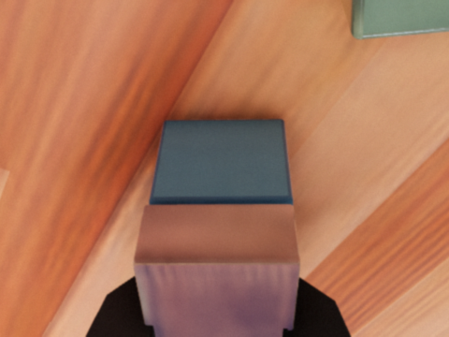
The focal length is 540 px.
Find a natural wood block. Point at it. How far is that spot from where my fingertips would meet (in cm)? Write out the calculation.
Where the fingertips would meet: pixel (221, 306), depth ~ 12.2 cm
Natural wood block: pixel (177, 262), depth ~ 9.3 cm
Ahead = object depth - fingertip depth = 9.3 - 12.2 = -2.9 cm
Right of the fingertips ~ -0.7 cm
Down from the fingertips ~ -1.5 cm
Distance = sqrt(ahead**2 + right**2 + down**2) = sqrt((-2.9)**2 + (-0.7)**2 + (-1.5)**2) = 3.3 cm
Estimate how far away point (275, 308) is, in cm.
10.1
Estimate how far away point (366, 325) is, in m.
0.182
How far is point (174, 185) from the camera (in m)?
0.109
